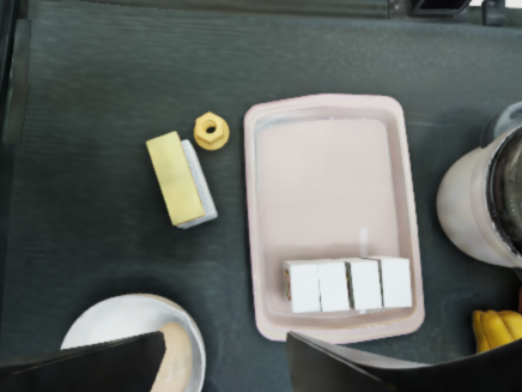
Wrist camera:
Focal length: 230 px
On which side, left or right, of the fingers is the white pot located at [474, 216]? That's right.
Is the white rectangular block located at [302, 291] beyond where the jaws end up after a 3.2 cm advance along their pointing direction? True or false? True
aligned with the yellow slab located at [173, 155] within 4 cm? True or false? False
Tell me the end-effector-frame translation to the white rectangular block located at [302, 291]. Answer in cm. The gripper should go 5.3 cm right, 2.6 cm down and 6.5 cm forward.
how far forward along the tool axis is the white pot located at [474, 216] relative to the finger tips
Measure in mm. 84 mm ahead.
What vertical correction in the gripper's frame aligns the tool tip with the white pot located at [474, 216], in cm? Move the gripper 2.9 cm up.
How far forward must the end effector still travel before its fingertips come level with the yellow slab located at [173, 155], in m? That'd be 0.122 m.
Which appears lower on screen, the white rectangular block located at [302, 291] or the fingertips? In the image, the fingertips appear lower than the white rectangular block located at [302, 291].
